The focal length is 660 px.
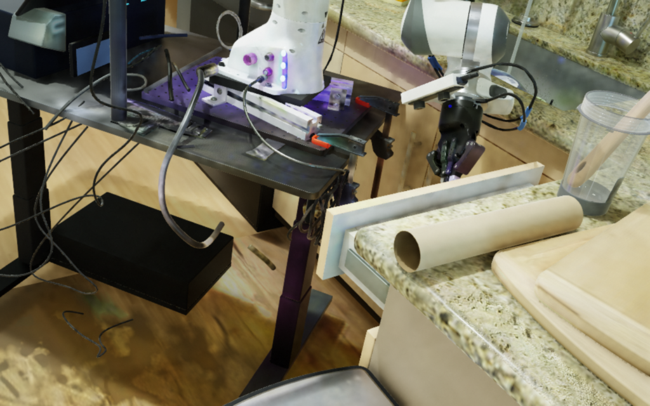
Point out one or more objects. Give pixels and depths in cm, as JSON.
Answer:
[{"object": "cardboard paper towel tube", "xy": [494, 236], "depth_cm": 78.5}, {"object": "tap", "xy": [602, 37], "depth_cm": 169.8}]

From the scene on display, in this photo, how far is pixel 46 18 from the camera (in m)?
1.274

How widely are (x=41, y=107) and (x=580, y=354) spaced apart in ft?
3.431

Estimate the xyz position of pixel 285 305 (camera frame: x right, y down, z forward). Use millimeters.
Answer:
(-95, 246, 1575)

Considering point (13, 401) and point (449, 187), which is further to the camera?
point (13, 401)

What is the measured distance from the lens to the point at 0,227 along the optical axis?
6.915 feet

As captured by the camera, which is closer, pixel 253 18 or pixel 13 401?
pixel 13 401

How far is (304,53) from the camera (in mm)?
1279

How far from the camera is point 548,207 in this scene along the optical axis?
84.4 centimetres

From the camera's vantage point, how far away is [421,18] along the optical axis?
43.74 inches

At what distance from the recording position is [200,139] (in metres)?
1.225

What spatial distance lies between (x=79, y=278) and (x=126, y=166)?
0.710 m

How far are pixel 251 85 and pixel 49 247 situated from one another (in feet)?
3.215

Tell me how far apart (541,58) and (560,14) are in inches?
6.90

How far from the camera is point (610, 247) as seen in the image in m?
0.809

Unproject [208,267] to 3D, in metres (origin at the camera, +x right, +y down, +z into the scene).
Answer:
(-0.321, 0.177, 1.811)

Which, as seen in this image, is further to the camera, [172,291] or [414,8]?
[172,291]

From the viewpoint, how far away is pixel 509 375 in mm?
649
